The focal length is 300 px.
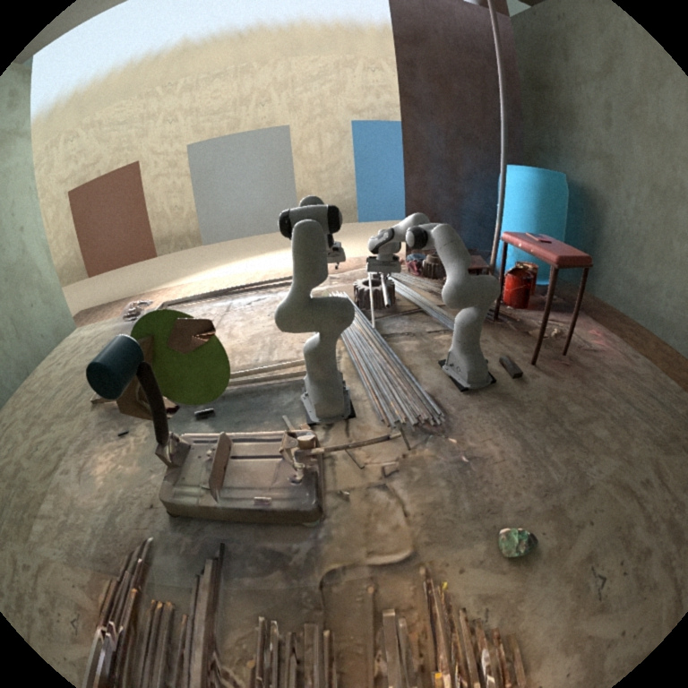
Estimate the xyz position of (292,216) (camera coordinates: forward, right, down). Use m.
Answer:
(0.910, -0.168, -0.416)

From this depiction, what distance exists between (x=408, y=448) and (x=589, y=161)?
8.295ft

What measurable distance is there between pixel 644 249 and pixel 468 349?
1.714 metres

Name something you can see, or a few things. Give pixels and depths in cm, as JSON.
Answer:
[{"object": "red stool", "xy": [563, 252], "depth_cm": 95.2}]

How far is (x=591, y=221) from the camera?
166.1cm

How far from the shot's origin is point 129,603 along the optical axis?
0.392m

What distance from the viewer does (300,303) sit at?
888mm

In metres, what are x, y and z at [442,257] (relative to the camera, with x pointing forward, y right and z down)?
(1.057, 0.372, -0.325)

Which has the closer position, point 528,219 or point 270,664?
point 270,664

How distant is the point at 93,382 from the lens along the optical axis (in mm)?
477

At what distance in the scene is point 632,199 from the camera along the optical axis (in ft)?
3.958

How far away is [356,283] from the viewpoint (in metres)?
1.759

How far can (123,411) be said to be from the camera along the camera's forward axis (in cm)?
68.9

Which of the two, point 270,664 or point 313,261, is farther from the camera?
point 313,261

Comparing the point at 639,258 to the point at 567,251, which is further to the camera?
the point at 639,258

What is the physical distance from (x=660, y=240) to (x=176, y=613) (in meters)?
2.867

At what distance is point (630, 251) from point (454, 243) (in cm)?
168.2

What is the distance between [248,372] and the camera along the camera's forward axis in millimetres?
1208
